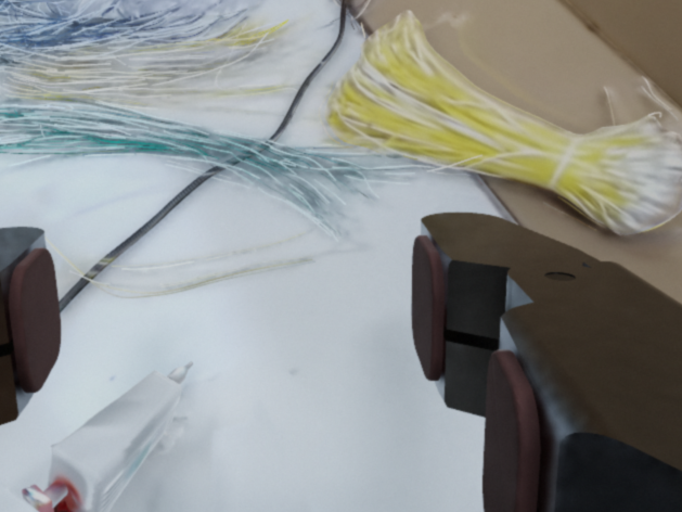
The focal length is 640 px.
I'm trying to figure out how much farther back the spot at [76, 112] is than the black power cord at [112, 255]. Any idea? Measure in metres.
0.065 m
Order the spot at [115, 8] and the spot at [654, 220] by distance to the camera: which is closest?
The spot at [654, 220]
From the camera's point of view, is the spot at [626, 189] more than 0.18 m away?
Yes
